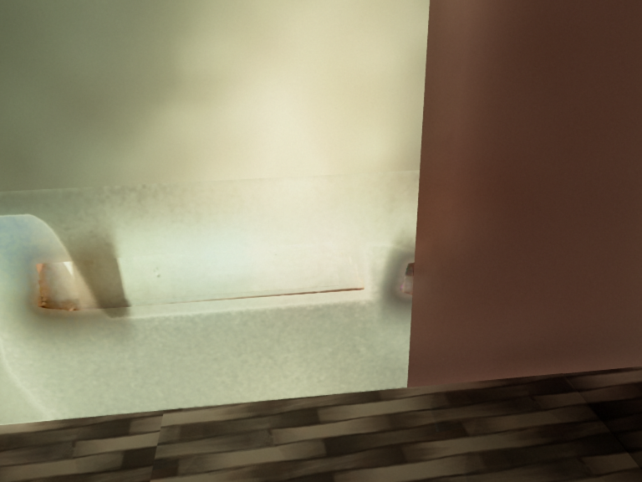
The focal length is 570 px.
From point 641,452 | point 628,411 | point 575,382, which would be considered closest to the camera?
point 641,452

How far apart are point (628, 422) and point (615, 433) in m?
0.078

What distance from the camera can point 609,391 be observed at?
1.885 meters

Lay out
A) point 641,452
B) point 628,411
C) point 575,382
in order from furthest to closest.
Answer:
point 575,382 > point 628,411 > point 641,452

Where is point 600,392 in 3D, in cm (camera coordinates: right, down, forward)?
(92.2, 49.7, 188.2)

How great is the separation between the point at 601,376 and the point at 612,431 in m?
0.272

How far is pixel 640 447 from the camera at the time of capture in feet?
5.437

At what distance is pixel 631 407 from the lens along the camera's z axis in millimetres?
1813

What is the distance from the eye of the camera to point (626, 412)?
1.789 meters

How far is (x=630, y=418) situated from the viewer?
1765mm

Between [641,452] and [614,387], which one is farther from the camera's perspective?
[614,387]

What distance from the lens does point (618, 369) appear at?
6.528 feet

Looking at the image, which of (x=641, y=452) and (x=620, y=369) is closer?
(x=641, y=452)

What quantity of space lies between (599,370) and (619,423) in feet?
0.877

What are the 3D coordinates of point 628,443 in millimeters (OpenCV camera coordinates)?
(900, 591, 1673)

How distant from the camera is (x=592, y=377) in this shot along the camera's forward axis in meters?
1.951

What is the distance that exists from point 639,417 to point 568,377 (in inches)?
9.58

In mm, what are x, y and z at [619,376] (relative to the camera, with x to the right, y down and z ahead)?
(1021, 464, 1952)

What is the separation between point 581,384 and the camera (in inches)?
75.56

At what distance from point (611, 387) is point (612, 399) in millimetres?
63

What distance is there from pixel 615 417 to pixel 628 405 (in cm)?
8.7

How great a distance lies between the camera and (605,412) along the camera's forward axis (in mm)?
1791

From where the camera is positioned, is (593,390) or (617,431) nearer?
(617,431)
